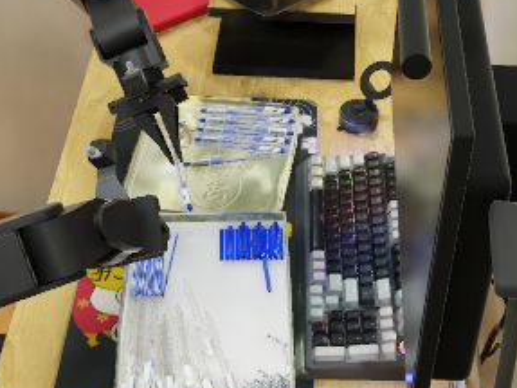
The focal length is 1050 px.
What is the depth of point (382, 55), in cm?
169.0
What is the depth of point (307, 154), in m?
1.50
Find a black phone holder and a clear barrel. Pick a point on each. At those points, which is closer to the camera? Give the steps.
Black phone holder: pixel (350, 118), depth ≈ 152.7 cm
Clear barrel: pixel (168, 383), depth ≈ 117.9 cm
Depths: 117.9 < 152.7
Answer: clear barrel
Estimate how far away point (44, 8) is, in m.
2.03
